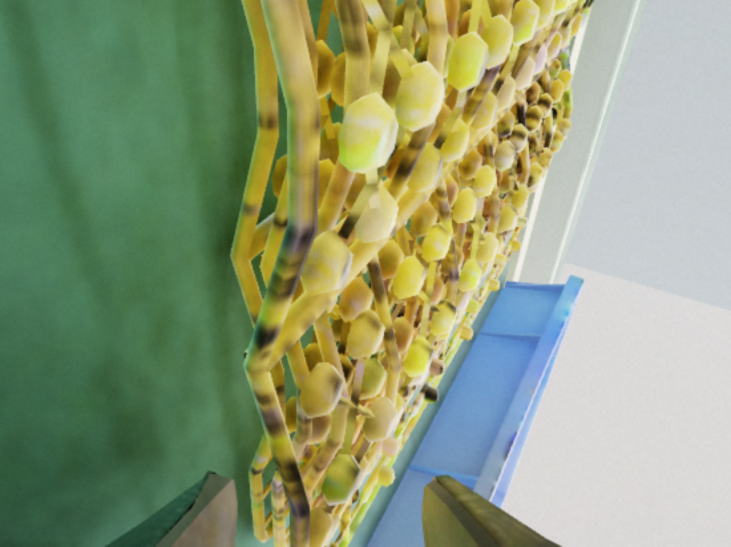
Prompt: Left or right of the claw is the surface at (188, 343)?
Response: Left.

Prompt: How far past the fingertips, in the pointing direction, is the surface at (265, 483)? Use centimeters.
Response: 3.4 centimeters.

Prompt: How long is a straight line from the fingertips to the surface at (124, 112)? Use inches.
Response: 2.8 inches.

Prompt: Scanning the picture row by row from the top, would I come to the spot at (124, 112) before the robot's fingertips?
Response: Yes.

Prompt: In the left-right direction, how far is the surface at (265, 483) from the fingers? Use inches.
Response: 0.6 inches to the left.

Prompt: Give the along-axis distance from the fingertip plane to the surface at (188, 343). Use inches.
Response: 0.6 inches.

